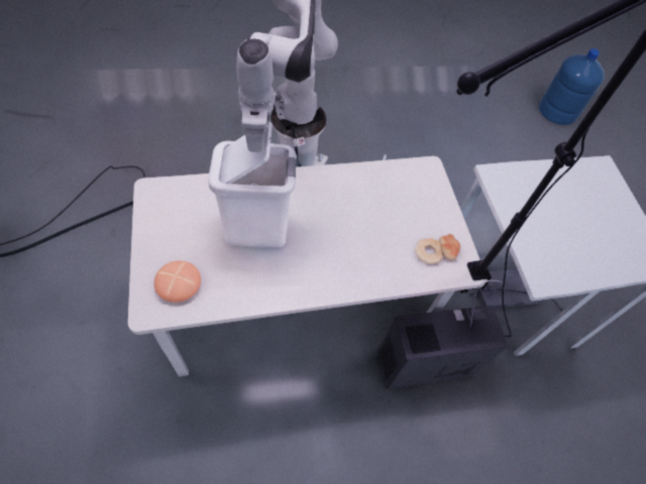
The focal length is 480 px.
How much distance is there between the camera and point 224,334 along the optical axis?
7.533ft

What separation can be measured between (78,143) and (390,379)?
2.227 metres

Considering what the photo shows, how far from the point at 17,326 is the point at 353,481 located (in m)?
1.677

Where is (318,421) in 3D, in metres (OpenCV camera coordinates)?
(-0.020, 0.794, 2.119)

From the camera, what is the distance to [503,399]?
224.1 cm

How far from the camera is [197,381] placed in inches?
85.34

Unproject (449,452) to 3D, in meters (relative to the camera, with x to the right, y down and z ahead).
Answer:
(0.553, 0.918, 2.098)

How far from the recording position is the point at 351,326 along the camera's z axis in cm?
237.2

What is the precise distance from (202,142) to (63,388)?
154.7 centimetres

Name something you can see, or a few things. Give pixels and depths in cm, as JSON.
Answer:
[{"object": "storage bin", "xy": [251, 205], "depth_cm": 147.6}, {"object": "computer", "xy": [455, 342], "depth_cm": 192.3}, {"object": "orange brown bread", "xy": [450, 250], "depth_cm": 171.2}]

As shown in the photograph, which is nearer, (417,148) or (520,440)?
(520,440)

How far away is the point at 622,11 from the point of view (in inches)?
28.59

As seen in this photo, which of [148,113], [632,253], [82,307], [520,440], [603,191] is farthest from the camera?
[148,113]

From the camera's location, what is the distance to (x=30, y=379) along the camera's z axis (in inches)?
83.16

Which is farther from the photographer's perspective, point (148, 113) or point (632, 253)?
point (148, 113)

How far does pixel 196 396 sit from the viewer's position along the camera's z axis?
213.3cm

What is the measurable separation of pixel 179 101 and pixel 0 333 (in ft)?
5.541

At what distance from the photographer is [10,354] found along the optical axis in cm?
216.2
